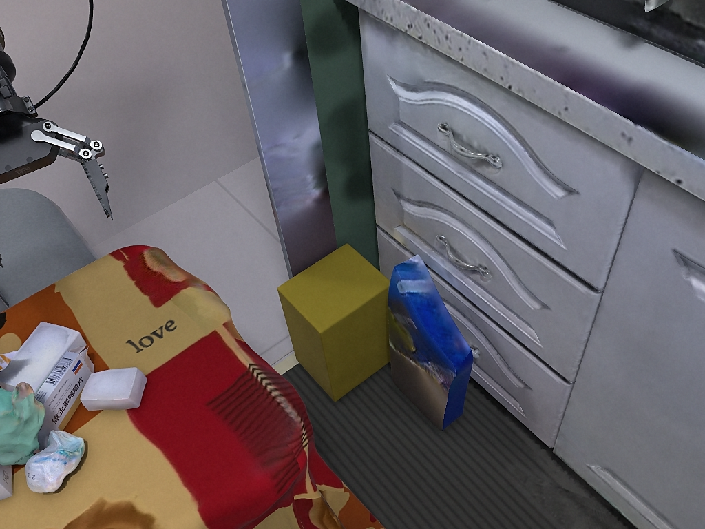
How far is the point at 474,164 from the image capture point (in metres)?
0.908

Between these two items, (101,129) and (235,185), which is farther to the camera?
(101,129)

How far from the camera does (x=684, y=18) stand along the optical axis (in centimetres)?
66.6

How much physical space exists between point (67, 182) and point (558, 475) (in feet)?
4.932

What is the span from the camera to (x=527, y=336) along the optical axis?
1.034 meters

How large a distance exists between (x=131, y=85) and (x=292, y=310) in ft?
4.358

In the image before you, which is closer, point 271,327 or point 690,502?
point 690,502

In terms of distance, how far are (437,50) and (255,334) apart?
83.2 centimetres

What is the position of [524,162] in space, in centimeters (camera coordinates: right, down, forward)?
(21.4, -12.7, 82.3)

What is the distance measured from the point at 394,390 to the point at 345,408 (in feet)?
0.347

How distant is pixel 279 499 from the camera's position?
76.3 cm

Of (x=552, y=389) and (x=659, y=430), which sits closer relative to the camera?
(x=659, y=430)

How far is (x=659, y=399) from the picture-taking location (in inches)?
33.60

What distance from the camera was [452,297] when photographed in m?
1.167

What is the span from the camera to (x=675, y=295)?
0.735 meters

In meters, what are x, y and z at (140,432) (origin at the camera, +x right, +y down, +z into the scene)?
(-0.241, 0.192, 0.753)

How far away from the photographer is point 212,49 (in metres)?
2.296
